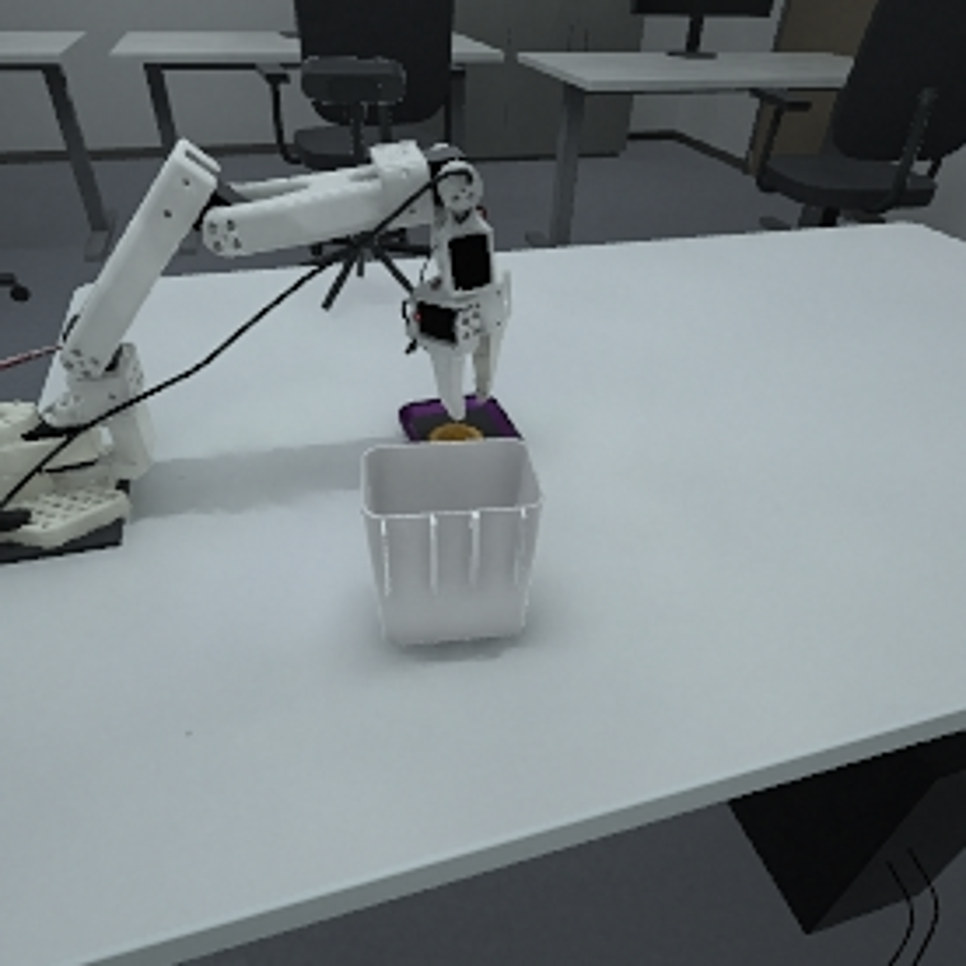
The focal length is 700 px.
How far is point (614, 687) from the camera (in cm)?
38.8
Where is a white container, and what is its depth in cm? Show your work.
Pixel: (467, 498)
Opposite edges: (449, 441), (462, 639)
Span in pixels = √((462 − 449)² + (639 − 441)²) = 198 px
Actual span ≈ 11.5 cm
Depth = focal length × actual span ÷ span in pixels = 700 × 11.5 ÷ 198 = 40.7 cm
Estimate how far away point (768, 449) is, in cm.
57.9
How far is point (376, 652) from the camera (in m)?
0.402
